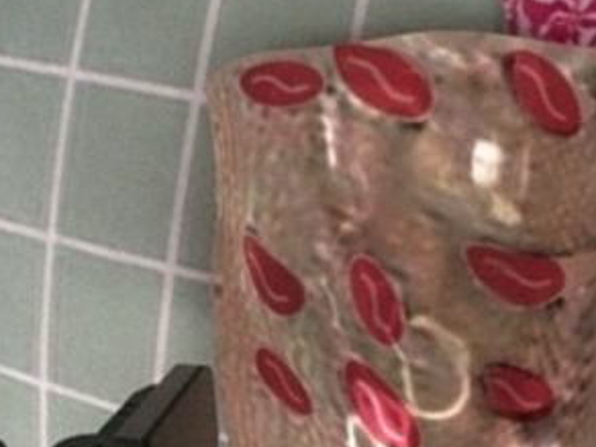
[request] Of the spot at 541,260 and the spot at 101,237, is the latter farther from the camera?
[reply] Yes
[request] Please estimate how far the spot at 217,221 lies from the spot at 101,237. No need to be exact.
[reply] 2 inches
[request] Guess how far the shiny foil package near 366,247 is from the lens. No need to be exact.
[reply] 5 inches
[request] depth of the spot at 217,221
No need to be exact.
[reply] 6 inches
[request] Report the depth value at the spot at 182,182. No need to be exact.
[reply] 7 inches
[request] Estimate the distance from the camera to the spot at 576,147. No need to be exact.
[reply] 5 inches
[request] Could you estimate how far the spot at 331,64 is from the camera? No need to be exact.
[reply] 5 inches
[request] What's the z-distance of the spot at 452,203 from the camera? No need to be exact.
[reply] 5 inches
